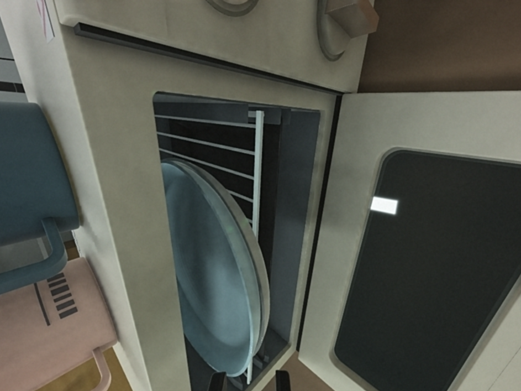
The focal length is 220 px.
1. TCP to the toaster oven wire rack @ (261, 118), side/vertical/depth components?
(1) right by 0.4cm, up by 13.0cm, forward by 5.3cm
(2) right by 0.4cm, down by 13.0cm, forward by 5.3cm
1
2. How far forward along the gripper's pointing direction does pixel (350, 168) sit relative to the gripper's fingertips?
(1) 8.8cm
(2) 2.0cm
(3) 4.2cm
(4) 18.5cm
1
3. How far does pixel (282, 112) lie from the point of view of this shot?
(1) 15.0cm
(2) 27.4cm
1
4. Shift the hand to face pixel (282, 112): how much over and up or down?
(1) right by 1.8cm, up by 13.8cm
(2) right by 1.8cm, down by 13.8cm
1
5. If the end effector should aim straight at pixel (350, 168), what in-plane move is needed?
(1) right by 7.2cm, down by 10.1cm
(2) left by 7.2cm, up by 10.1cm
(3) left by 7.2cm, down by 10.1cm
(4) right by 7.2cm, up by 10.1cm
4
